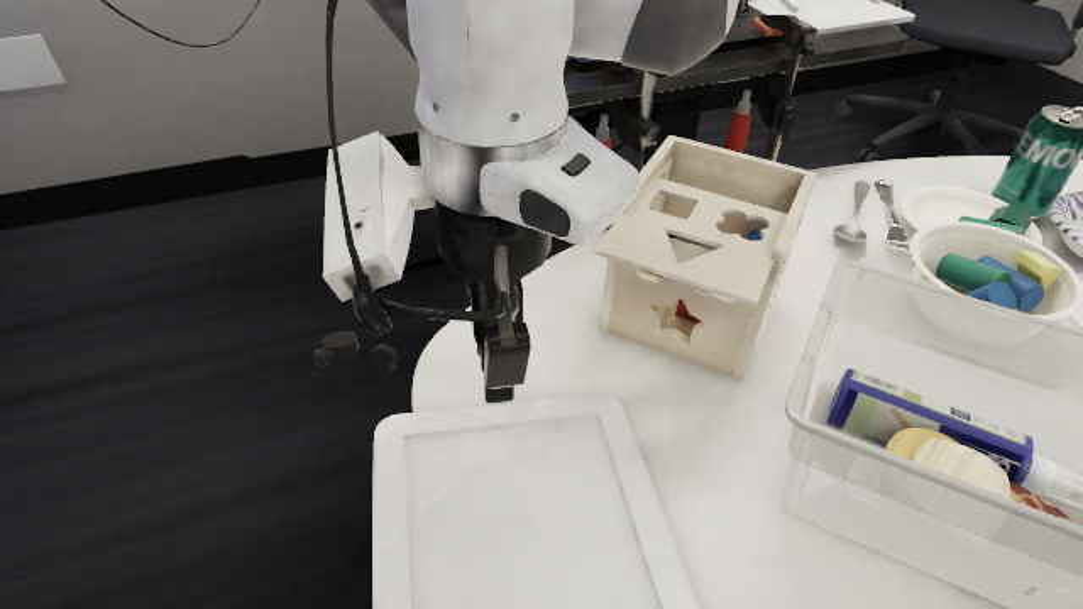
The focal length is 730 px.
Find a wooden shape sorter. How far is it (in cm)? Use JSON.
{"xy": [733, 307], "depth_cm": 60.3}
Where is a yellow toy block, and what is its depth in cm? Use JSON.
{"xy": [1036, 271], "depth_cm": 68.5}
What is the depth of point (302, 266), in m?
1.946
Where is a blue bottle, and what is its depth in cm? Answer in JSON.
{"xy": [884, 406], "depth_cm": 56.3}
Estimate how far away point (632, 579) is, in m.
0.489
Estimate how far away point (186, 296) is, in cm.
182.9
